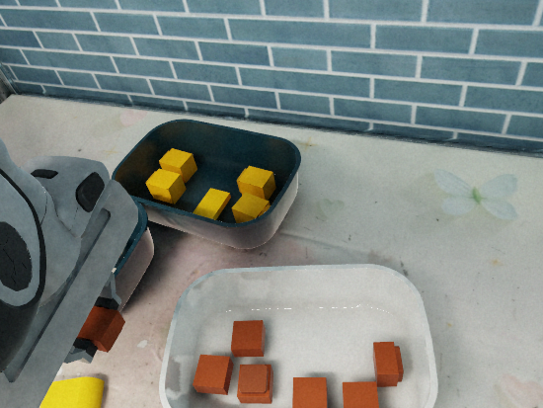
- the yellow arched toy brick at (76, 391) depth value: 468 mm
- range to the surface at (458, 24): 556 mm
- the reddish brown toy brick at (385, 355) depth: 437 mm
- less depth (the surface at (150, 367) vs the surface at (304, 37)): the surface at (150, 367)
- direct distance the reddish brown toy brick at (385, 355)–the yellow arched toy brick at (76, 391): 311 mm
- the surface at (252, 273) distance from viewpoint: 483 mm
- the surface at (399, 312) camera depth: 485 mm
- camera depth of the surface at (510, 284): 503 mm
